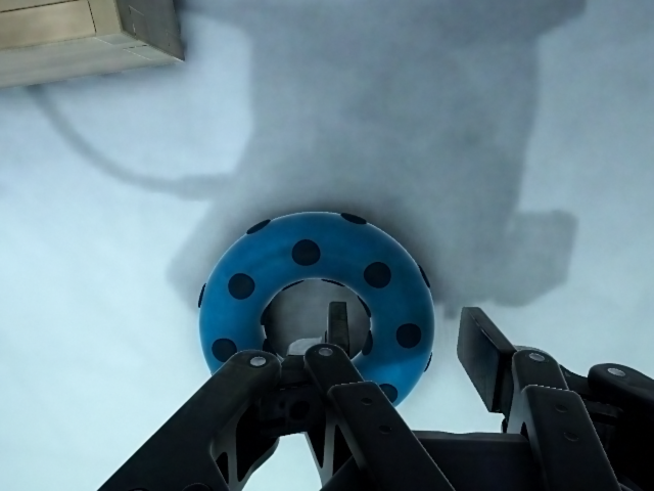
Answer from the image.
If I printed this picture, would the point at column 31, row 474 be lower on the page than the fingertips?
yes
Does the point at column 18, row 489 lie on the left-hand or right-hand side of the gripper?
left
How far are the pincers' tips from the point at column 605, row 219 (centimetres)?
~9.8 cm
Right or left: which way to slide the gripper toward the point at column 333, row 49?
left
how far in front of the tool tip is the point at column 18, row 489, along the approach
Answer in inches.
~0.7 in
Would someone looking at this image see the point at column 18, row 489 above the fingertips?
no
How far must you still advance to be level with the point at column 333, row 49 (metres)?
~0.024 m
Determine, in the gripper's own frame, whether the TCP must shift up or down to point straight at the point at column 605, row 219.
up
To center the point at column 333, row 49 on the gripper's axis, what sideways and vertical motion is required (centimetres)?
left by 2.7 cm / up by 10.2 cm
